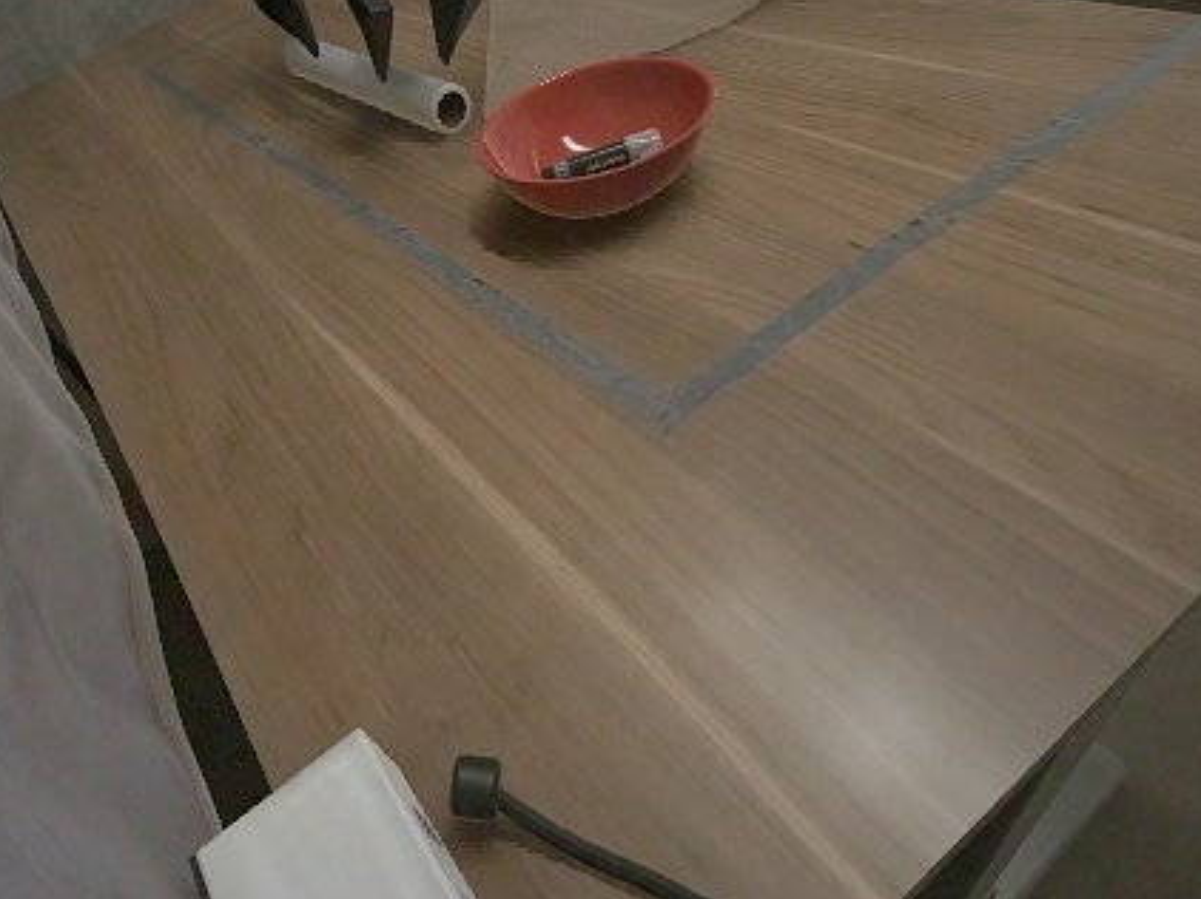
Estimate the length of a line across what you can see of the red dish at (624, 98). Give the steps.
Physical size ≈ 15.4 cm
Edge pixels: (503, 185), (713, 80)
Apparent size = √((713 - 503)² + (185 - 80)²) = 235 px
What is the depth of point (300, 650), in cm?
37.7
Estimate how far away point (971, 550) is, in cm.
31.7
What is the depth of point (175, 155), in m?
0.86
